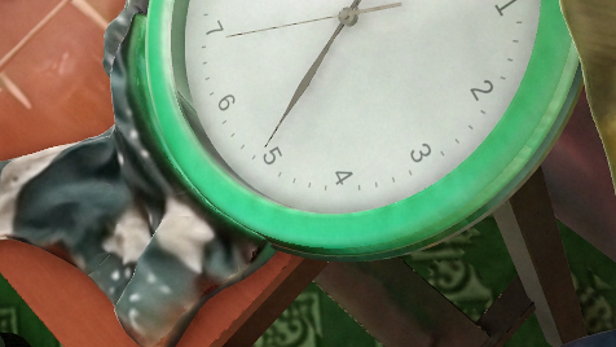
### Do you think the spot at pixel (519, 238) or the spot at pixel (88, 206) is closer to the camera? Answer in a sentence.
Of the spot at pixel (519, 238) and the spot at pixel (88, 206), nearest the camera position is the spot at pixel (88, 206).

### Next: the spot at pixel (263, 64) or the spot at pixel (555, 42), which is closer to the camera? Answer in a sentence.
Of the spot at pixel (263, 64) and the spot at pixel (555, 42), the one in front from the camera's view is the spot at pixel (555, 42).

### The spot at pixel (403, 88) — depth? Answer in a sentence.
The range from the camera to the spot at pixel (403, 88) is 534mm.

### How far from the camera would you say the spot at pixel (453, 218) is? Answer in a sentence.
From the viewpoint of this photo, the spot at pixel (453, 218) is 497mm away.

